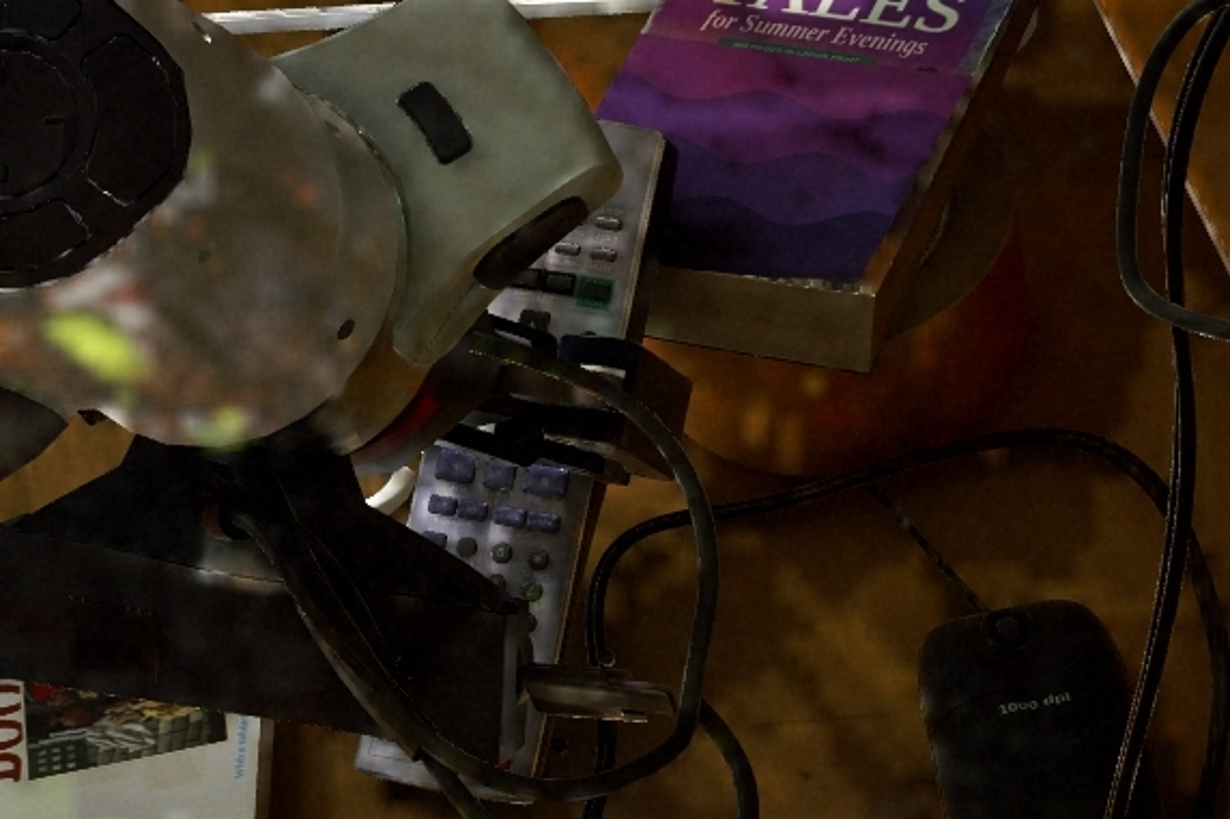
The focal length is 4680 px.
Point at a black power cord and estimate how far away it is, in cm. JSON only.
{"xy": [1177, 540], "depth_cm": 87.2}
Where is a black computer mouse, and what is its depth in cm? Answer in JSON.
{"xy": [1046, 766], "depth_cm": 121.8}
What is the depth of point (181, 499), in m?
1.118
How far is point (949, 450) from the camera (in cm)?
133.0
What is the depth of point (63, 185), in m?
0.952
